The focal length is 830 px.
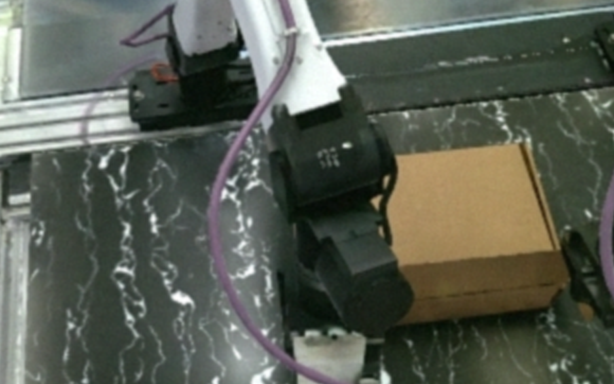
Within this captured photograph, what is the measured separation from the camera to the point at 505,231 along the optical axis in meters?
0.927

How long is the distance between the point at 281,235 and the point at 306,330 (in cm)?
28.0

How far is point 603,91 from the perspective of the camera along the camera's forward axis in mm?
1127

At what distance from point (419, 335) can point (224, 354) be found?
0.696 ft

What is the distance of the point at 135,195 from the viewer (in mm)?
1017

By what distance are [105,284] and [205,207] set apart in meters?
0.156

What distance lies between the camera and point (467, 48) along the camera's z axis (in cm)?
115.8

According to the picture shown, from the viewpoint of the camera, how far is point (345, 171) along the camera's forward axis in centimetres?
62.5

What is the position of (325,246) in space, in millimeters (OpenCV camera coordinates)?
(13, 43, 656)

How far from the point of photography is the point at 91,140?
41.80 inches

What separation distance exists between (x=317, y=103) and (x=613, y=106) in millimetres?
614

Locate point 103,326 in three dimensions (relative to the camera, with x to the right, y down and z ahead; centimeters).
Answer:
(-22.9, 15.2, 91.5)

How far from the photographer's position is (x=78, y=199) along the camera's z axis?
1.012 meters

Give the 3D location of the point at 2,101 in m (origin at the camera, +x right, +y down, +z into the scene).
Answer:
(-0.419, -0.127, 1.111)

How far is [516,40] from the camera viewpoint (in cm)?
116.7

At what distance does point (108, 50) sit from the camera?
1.151 meters
